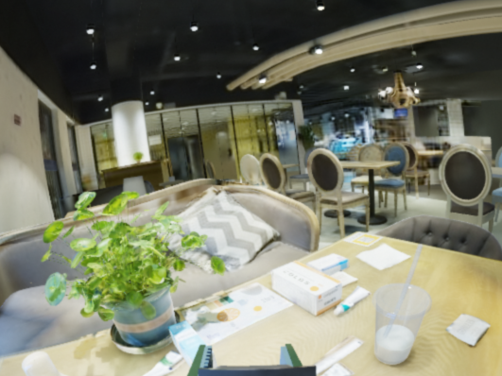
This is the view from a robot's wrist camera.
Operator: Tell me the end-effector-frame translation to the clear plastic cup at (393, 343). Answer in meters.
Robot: right 0.217, then down 0.094, then forward 0.158
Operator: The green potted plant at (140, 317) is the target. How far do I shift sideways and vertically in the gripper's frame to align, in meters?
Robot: left 0.179, then down 0.094
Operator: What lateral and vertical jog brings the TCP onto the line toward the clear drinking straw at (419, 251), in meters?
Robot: right 0.237, then up 0.040
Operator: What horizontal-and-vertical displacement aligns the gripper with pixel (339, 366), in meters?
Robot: right 0.150, then down 0.141
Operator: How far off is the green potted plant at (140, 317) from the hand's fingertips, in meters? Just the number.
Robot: 0.347
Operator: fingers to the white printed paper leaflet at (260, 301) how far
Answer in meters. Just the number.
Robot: 0.441
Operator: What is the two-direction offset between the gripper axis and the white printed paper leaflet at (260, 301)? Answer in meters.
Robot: right 0.045, then down 0.104
